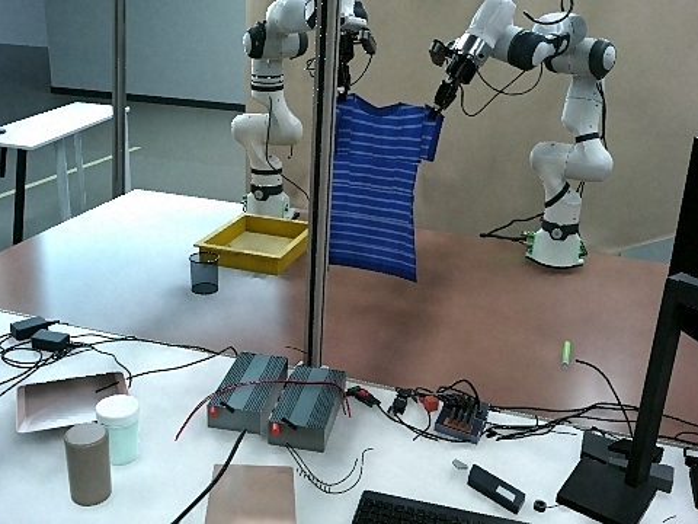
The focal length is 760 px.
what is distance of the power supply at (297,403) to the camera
5.2ft.
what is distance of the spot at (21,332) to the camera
6.1ft.
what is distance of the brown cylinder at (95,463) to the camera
4.3ft.
